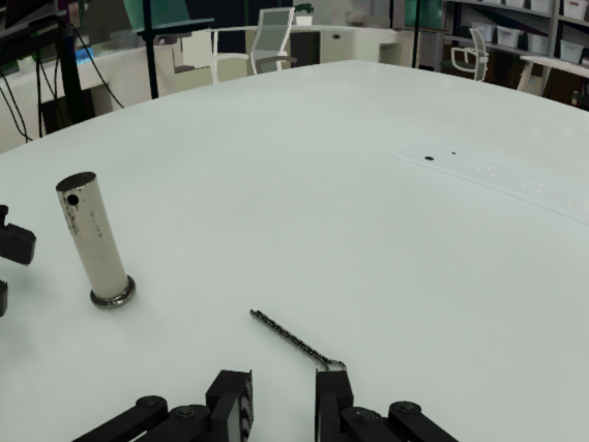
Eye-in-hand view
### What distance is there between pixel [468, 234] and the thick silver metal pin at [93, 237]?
~20.8 cm.

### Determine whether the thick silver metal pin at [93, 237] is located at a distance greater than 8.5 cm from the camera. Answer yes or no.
Yes.

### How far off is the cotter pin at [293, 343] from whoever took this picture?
~15.0 cm.

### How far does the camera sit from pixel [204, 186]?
~28.7 cm.

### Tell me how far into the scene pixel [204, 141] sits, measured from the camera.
~38.3 cm.

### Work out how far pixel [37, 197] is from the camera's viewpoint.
~29.3 cm.

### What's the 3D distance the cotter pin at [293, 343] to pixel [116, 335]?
~8.2 cm.

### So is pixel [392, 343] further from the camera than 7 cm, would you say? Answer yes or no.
Yes.

